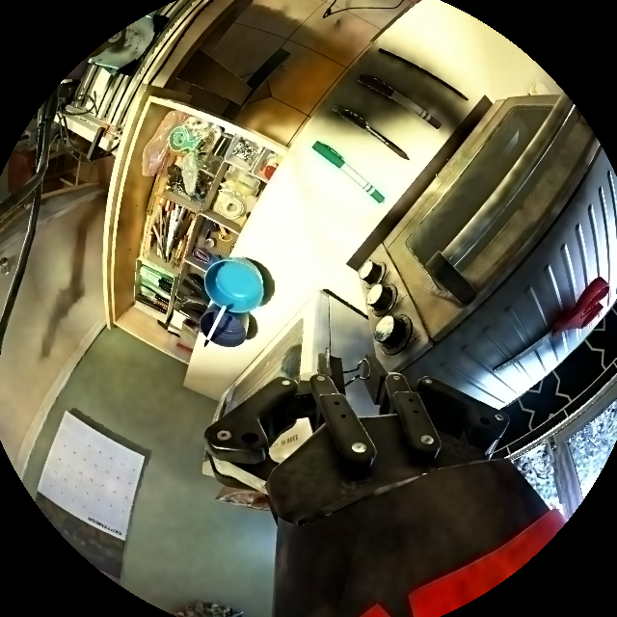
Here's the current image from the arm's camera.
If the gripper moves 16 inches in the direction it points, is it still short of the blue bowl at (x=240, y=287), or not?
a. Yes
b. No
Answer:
b
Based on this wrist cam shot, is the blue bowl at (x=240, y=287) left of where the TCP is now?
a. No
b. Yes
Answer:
b
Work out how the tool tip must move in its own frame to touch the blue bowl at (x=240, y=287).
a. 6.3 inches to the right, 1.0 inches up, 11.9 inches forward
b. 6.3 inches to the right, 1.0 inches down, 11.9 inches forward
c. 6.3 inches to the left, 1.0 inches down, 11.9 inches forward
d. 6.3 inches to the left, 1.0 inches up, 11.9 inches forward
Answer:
d
